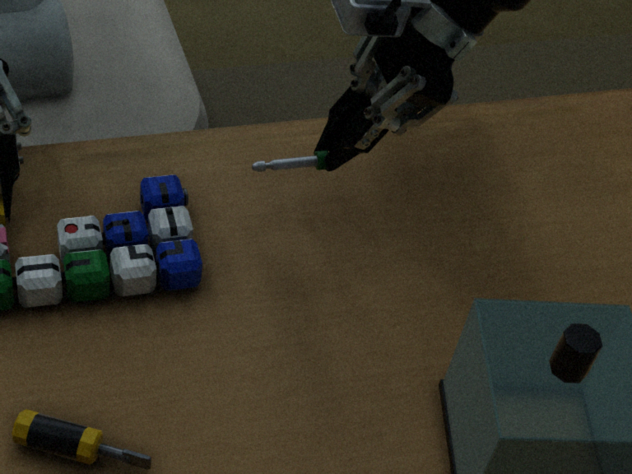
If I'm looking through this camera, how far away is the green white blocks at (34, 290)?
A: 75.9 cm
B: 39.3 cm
A
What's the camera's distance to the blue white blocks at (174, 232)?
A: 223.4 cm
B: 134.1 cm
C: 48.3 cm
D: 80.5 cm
D
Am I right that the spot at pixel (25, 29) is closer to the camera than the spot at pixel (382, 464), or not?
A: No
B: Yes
A
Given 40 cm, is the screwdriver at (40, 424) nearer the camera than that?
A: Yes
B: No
B
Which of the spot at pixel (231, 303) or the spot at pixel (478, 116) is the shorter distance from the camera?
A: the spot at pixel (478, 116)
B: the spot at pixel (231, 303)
B
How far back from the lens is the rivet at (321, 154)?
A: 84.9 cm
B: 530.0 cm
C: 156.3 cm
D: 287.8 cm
A
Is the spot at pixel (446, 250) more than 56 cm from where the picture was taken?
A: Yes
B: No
A
